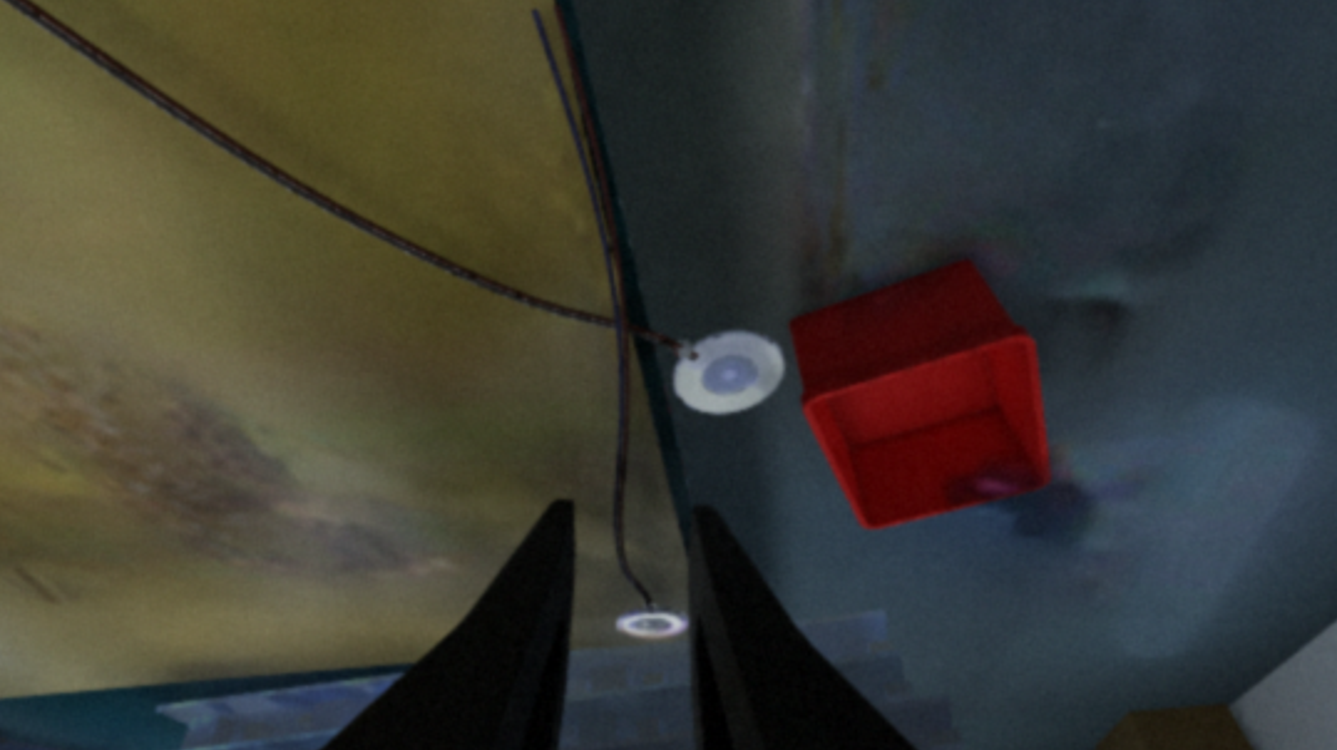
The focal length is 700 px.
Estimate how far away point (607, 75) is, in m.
0.85
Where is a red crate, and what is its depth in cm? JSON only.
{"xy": [915, 448], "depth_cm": 132.5}
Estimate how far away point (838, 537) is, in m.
1.65
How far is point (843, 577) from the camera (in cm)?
179.6
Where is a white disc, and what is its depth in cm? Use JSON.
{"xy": [647, 627], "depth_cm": 15.5}
